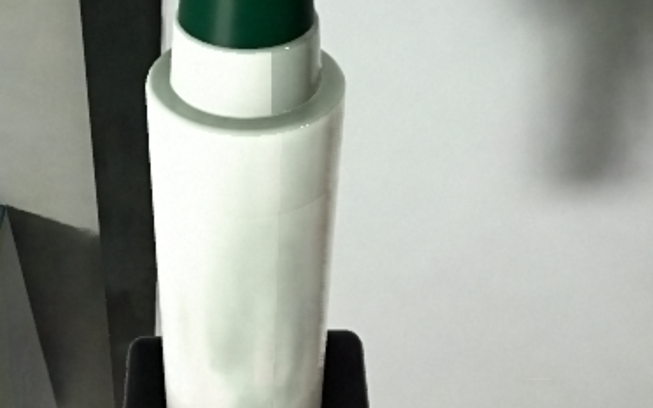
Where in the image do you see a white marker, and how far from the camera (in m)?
(261, 359), 0.091 m

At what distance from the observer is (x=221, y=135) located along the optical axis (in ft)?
0.24

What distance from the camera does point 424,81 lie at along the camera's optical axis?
232 mm

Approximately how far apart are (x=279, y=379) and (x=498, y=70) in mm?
151

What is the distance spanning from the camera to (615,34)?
21.6cm

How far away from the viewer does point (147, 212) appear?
28.7cm

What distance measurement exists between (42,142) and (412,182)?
0.391 feet

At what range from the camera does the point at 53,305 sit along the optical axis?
1.295 feet

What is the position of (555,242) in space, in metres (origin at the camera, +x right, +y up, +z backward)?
(0.072, -0.012, -0.298)

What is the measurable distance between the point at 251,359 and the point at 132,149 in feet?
0.57

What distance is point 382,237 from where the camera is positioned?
299mm

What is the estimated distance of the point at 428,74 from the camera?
22.9 cm

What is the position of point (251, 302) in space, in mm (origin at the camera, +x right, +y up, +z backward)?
(-7, -9, -85)

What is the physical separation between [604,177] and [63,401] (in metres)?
0.35

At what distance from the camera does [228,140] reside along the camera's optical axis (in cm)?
7.4
